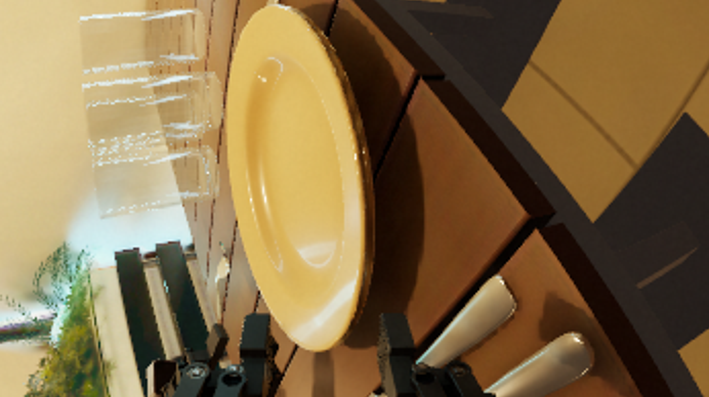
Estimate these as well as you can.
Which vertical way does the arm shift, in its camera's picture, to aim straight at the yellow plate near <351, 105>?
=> up
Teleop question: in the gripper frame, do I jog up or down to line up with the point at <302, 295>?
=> down
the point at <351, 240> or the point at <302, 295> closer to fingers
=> the point at <351, 240>
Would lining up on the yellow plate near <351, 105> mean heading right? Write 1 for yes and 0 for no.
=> 1
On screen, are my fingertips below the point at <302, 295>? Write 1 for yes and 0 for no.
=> 1
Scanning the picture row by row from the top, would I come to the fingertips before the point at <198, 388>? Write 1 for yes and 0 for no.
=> 1
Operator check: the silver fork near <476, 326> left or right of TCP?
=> right
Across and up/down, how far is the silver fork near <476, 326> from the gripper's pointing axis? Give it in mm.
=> right: 65 millimetres, down: 23 millimetres
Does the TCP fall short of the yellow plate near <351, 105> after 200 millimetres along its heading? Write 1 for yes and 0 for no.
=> 0
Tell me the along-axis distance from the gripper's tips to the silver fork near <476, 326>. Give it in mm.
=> 37 millimetres
